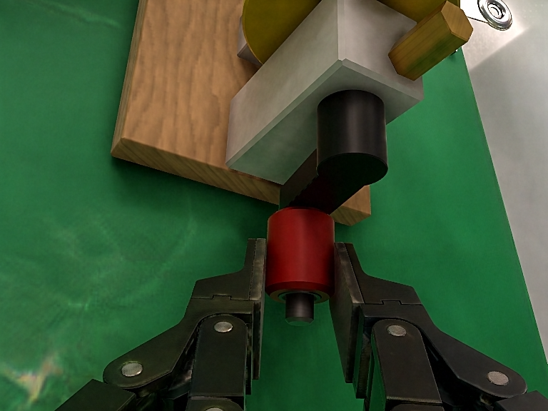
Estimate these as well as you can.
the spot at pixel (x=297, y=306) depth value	15.1 cm
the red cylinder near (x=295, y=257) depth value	15.1 cm
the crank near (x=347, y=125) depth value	13.5 cm
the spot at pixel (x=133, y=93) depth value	17.0 cm
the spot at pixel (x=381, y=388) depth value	10.2 cm
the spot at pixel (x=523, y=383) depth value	10.1 cm
